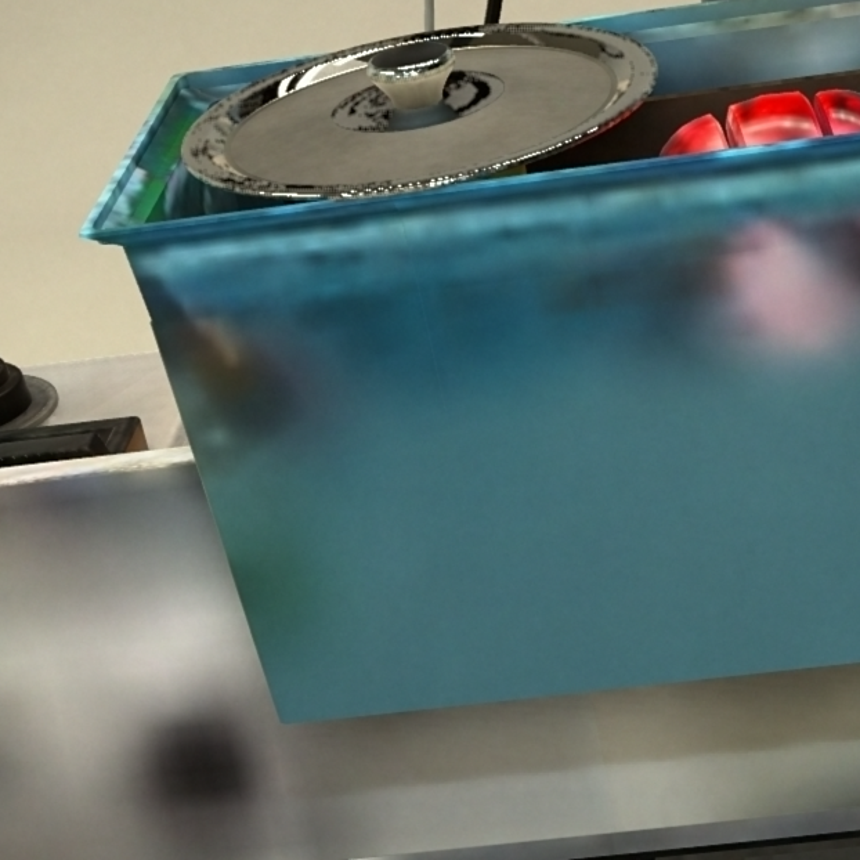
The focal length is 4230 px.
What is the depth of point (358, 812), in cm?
92.3
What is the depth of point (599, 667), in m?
0.87
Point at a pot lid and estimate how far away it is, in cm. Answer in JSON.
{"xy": [480, 76], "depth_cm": 87.3}
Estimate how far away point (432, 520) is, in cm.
85.9
